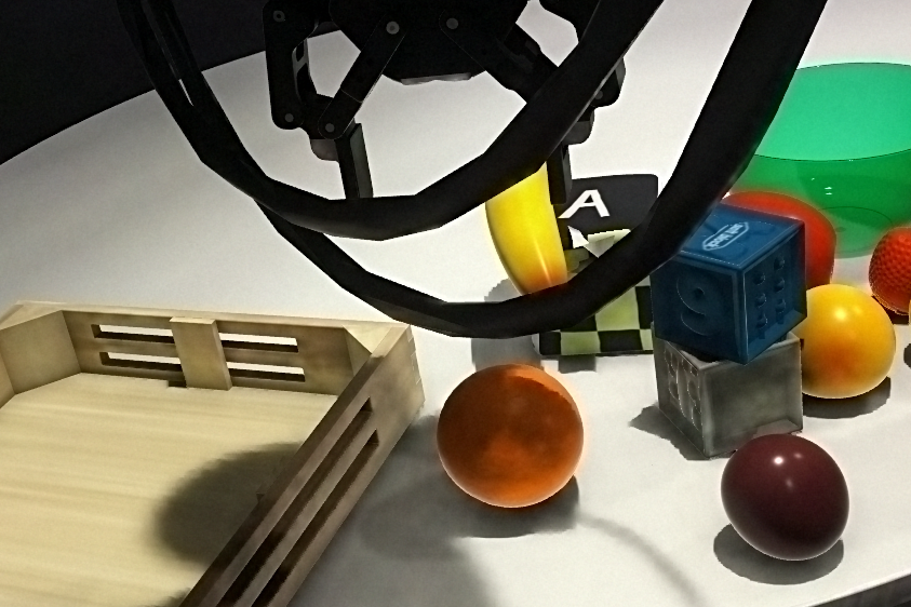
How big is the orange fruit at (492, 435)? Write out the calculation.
Physical span ≈ 7.1 cm
Opposite edges: (436, 435), (583, 435)
Apparent span = 583 − 436 = 147 px
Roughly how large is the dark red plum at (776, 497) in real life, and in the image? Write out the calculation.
Physical span ≈ 5.3 cm
Opposite edges: (720, 497), (849, 497)
Apparent span = 849 − 720 = 129 px
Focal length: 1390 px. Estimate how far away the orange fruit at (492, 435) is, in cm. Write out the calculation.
Depth = focal length × physical span / apparent span = 1390 × 7.1 / 147 = 67.1 cm
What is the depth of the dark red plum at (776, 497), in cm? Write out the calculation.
Depth = focal length × physical span / apparent span = 1390 × 5.3 / 129 = 57.1 cm
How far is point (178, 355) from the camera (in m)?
0.854
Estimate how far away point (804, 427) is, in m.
0.707
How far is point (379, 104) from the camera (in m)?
1.257
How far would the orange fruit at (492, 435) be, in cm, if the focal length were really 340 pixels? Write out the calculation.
Depth = focal length × physical span / apparent span = 340 × 7.1 / 147 = 16.4 cm
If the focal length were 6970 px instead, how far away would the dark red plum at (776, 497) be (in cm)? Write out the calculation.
Depth = focal length × physical span / apparent span = 6970 × 5.3 / 129 = 286.4 cm
